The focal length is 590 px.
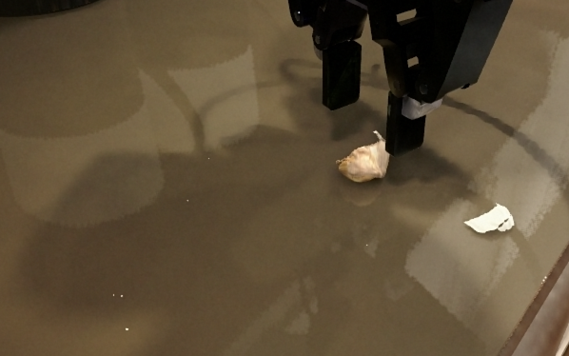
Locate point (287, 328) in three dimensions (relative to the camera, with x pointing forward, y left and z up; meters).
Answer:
(0.270, -0.002, -0.069)

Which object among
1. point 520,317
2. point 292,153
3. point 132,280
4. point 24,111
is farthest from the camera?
point 24,111

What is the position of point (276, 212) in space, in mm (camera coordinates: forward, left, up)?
(332, 4, -19)

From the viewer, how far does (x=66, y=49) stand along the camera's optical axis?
49.6 cm

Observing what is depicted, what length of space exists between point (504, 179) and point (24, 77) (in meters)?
0.35

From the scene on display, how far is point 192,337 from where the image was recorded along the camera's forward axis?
0.27 m

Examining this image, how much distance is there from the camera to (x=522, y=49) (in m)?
0.47

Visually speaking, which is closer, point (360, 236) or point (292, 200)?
point (360, 236)

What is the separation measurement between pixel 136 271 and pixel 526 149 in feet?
0.80

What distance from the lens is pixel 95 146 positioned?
1.272ft

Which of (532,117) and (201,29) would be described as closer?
(532,117)

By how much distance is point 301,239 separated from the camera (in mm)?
314

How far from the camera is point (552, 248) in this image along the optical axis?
301 millimetres

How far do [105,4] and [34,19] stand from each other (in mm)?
63

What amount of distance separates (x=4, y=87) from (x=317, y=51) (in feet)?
0.82

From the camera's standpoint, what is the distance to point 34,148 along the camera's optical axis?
1.272 feet

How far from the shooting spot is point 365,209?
13.01 inches
